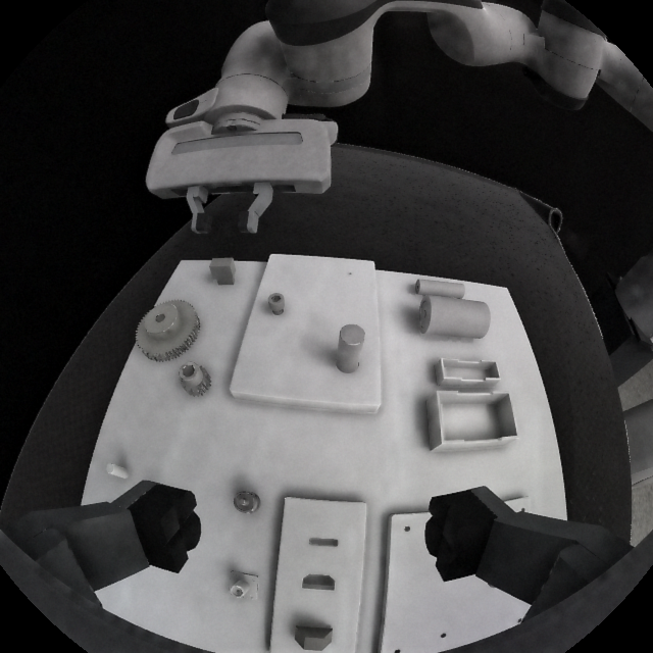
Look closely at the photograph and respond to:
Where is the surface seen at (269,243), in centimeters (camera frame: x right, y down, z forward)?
(-6.8, -9.9, 31.7)

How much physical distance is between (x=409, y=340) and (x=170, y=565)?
22.2 cm

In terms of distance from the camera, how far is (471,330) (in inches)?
8.35

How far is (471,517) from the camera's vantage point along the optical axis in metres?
0.04

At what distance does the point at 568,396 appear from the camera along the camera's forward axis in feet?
0.66

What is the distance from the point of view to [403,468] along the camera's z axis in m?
0.17

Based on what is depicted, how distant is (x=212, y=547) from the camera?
126mm

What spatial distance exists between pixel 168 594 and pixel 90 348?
0.772ft

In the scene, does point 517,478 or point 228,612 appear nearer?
point 228,612

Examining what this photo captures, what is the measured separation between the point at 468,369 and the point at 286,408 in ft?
0.50

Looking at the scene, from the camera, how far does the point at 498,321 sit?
9.73 inches

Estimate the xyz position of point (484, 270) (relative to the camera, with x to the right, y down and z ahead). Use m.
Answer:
(0.198, -0.070, 0.307)

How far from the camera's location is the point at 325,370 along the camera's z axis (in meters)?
0.20

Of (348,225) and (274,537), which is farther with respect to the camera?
(348,225)

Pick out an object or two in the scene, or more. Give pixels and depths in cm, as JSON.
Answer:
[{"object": "thick grey cylinder", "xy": [437, 317], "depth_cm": 21.0}, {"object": "large grey gear", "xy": [158, 328], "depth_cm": 20.2}, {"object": "dark grey tapered block", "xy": [323, 635], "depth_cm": 8.3}, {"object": "dark grey stepped cylinder", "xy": [243, 503], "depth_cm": 13.0}, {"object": "grey rectangular block", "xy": [224, 266], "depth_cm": 24.1}, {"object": "grey peg", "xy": [345, 349], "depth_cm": 17.2}]

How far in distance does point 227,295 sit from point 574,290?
0.48 meters

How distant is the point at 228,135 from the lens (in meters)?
0.22

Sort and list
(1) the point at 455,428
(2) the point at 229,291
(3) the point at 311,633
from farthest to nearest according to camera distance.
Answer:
(2) the point at 229,291 > (1) the point at 455,428 > (3) the point at 311,633
